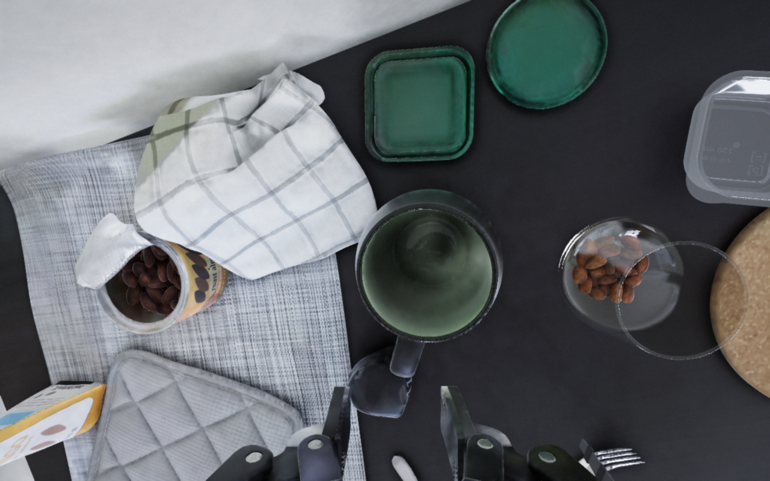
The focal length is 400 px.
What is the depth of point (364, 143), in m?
0.347
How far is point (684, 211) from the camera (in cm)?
31.7
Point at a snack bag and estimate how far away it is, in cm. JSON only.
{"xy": [60, 404], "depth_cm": 35.9}
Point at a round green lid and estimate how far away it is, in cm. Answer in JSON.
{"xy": [553, 34], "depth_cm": 31.3}
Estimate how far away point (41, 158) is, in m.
0.361
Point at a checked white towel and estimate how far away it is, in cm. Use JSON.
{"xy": [223, 154], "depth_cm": 30.1}
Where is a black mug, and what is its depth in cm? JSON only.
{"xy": [423, 277], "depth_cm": 34.6}
